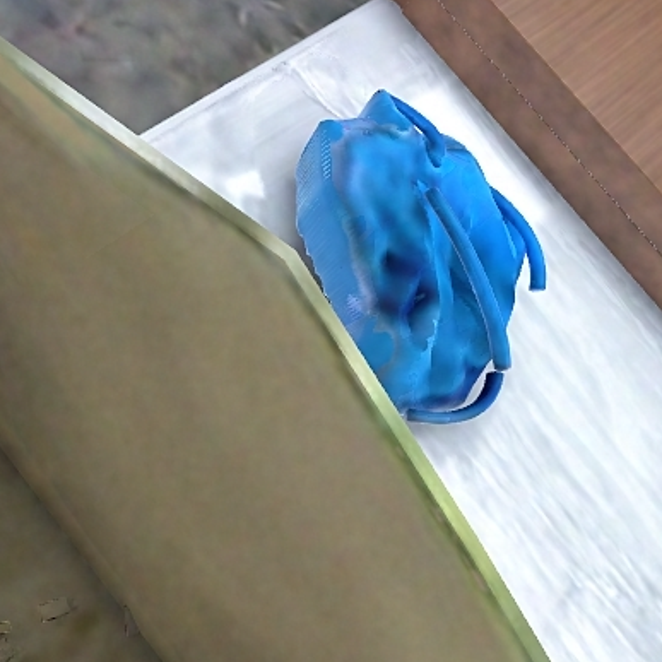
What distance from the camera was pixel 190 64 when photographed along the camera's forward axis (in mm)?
1327

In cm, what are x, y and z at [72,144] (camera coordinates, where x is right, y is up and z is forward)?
(-5.3, 3.8, 18.5)

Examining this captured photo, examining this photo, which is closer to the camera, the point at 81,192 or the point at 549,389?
the point at 81,192

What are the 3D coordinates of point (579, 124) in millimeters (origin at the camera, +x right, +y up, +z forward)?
(123, 103, 444)

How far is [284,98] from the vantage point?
1.404ft

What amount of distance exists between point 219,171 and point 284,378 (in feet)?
0.725

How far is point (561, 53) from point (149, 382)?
31.1 centimetres

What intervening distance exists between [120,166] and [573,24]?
1.136ft

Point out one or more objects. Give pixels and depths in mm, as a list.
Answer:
- wooden board (423, 16): 473 mm

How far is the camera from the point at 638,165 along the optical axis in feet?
1.434

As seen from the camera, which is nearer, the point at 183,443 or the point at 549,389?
the point at 183,443

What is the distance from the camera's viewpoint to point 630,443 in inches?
17.08

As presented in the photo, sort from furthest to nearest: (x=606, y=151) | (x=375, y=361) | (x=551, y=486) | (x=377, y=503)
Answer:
1. (x=606, y=151)
2. (x=551, y=486)
3. (x=375, y=361)
4. (x=377, y=503)

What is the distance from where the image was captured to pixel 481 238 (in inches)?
14.63

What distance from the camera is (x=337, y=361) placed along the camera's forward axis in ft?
0.603

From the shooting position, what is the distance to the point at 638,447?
43.5 cm

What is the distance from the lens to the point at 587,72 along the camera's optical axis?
1.471 ft

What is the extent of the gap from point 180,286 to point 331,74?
27.1 centimetres
